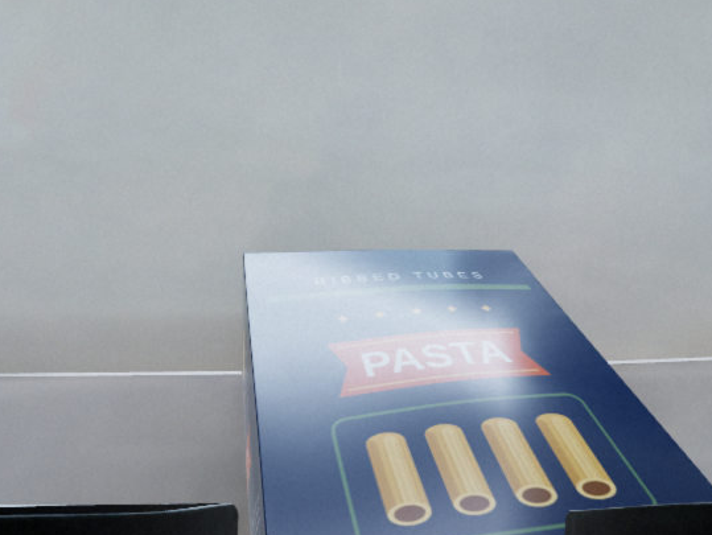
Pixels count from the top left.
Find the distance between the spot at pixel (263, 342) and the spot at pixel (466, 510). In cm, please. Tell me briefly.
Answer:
They're about 9.7 cm apart.
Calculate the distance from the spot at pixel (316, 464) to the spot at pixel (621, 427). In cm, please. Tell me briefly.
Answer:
Estimated: 10.9 cm.
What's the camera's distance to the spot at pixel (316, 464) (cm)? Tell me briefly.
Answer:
The camera is 17.9 cm from the spot at pixel (316, 464).
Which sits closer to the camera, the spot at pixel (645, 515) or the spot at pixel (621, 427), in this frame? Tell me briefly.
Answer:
The spot at pixel (645, 515), I think.
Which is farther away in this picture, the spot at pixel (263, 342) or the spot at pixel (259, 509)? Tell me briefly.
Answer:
The spot at pixel (263, 342) is the farther one.
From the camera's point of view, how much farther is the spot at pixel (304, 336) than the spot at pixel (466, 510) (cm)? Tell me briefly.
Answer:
It's 6.1 cm deeper.
